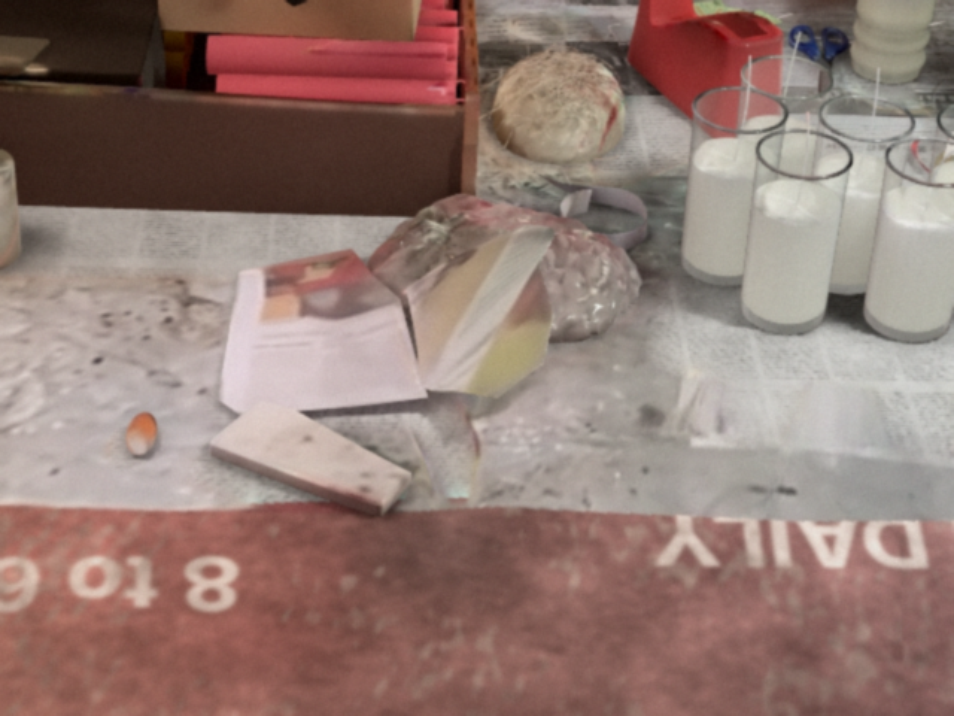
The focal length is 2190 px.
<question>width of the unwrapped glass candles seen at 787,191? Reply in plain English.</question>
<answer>It's about 0.07 m across.</answer>
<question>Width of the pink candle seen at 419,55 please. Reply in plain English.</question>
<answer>Just about 0.03 m.</answer>
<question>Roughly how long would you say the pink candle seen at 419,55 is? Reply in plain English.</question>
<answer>0.22 m end to end.</answer>
